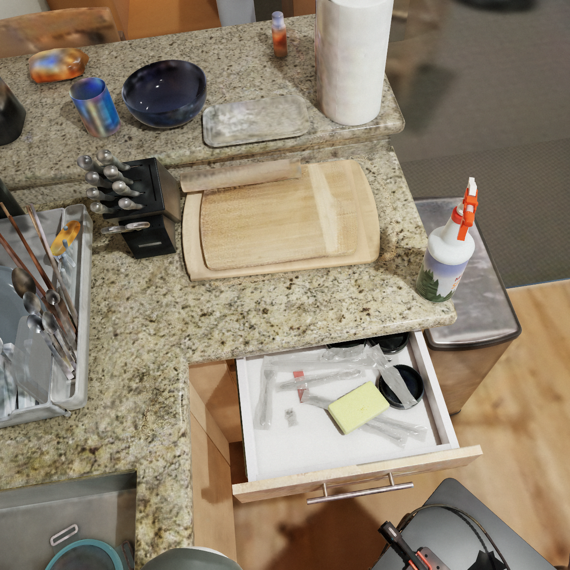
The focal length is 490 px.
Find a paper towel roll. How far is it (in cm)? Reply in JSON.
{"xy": [359, 34], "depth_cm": 96.9}
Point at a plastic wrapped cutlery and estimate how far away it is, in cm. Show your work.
Position in the image: (385, 369)
Edge pixels: (372, 346), (411, 406)
Size in pixels = √((411 - 372)² + (406 - 346)²) = 72 px
True size ≈ 14.9 cm
Distance from the camera = focal length × true size / size in pixels = 490 × 14.9 / 72 = 101.4 cm
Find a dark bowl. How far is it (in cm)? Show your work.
Position in the image: (173, 81)
Edge pixels: (122, 99), (207, 89)
Size in pixels = √((207 - 122)² + (99 - 89)²) = 86 px
True size ≈ 20.7 cm
Distance from the camera = focal length × true size / size in pixels = 490 × 20.7 / 86 = 117.9 cm
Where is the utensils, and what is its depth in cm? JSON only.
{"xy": [21, 282], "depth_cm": 84.8}
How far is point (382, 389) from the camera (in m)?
1.028
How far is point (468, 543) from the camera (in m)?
0.884
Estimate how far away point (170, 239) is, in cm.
109.3
